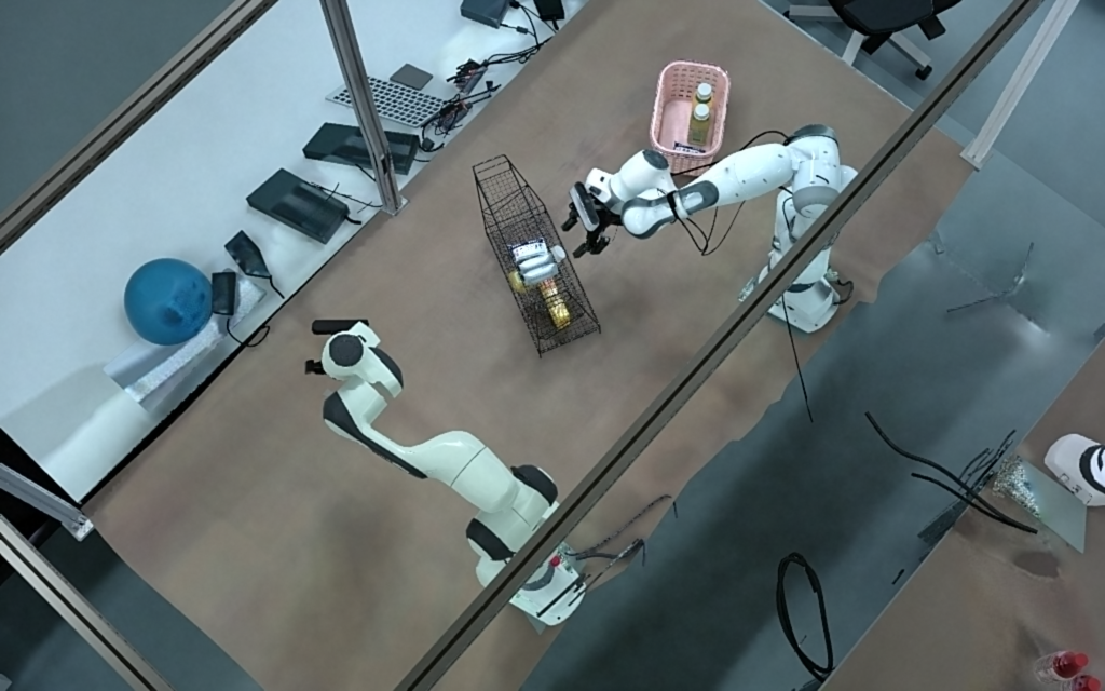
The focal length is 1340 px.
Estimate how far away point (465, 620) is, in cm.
219.4
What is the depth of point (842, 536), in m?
4.233
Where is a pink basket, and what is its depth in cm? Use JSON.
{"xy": [667, 133], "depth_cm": 384.6}
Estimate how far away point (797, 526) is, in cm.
424.6
